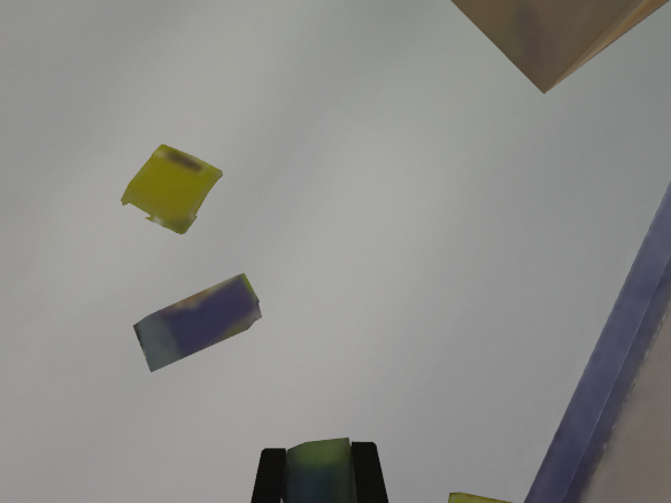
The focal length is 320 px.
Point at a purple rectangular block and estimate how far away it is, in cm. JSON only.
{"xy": [218, 301], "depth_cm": 14.6}
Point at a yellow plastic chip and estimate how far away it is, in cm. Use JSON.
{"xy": [184, 192], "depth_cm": 15.5}
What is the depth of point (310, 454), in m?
0.099
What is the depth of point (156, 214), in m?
0.153
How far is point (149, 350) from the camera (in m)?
0.142
